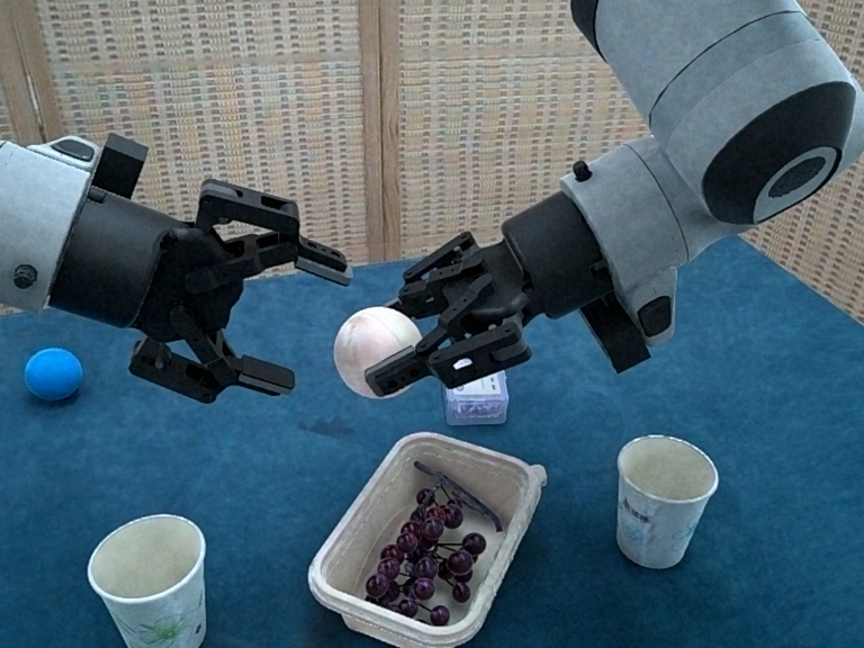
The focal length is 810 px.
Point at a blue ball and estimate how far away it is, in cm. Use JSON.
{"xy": [62, 368], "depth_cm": 77.2}
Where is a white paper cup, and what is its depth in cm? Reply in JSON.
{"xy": [664, 466], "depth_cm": 64.7}
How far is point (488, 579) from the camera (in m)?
0.547
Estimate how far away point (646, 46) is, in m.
0.429
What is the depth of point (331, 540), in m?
0.575
